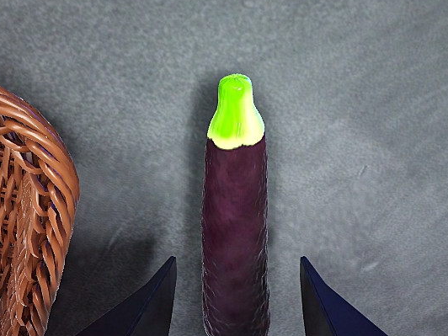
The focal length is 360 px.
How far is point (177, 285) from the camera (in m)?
0.236
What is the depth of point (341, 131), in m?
0.186
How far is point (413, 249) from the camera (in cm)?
22.3
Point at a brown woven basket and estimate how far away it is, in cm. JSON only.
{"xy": [47, 217], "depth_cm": 14.0}
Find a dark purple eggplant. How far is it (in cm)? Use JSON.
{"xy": [232, 255], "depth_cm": 17.9}
